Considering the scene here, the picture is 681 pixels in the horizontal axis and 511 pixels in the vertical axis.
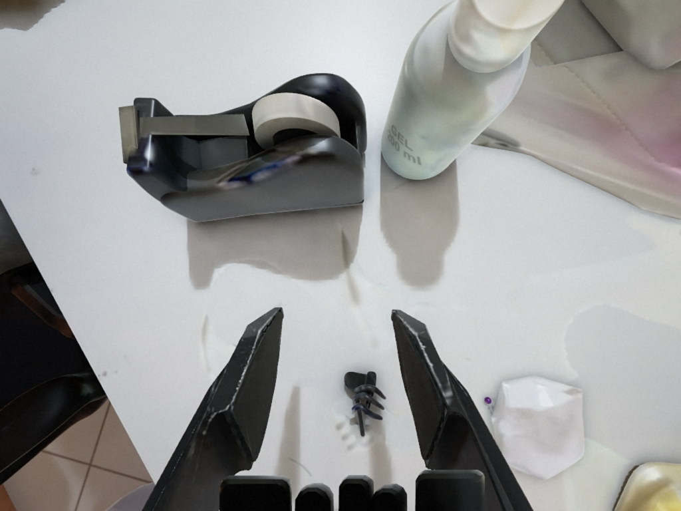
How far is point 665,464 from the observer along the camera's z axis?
0.168m

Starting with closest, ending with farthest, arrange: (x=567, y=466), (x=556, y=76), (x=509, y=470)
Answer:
(x=509, y=470) → (x=567, y=466) → (x=556, y=76)

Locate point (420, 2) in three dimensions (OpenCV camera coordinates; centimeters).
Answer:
(6.7, -21.1, 19.6)

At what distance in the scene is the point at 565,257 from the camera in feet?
0.606

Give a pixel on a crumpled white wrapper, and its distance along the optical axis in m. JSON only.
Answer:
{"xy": [534, 440], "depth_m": 0.165}

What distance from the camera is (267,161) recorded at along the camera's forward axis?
0.401 ft

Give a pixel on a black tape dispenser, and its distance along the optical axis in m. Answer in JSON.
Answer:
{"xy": [296, 126], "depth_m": 0.112}

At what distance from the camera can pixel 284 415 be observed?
7.01 inches

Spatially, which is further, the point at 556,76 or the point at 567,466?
the point at 556,76

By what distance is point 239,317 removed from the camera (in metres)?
0.182

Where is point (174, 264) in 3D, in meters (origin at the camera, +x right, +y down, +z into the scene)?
(-0.131, 0.007, 0.184)

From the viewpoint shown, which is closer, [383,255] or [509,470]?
[509,470]

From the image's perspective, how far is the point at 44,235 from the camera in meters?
0.186

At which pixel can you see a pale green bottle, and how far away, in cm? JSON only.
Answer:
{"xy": [441, 106], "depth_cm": 11.2}

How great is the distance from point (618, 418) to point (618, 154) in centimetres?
20.3

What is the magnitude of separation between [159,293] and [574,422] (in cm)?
32.1

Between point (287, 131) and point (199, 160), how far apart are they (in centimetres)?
6.6

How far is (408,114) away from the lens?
12.8cm

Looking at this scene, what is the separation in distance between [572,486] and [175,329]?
1.061 ft

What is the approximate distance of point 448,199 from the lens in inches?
7.37
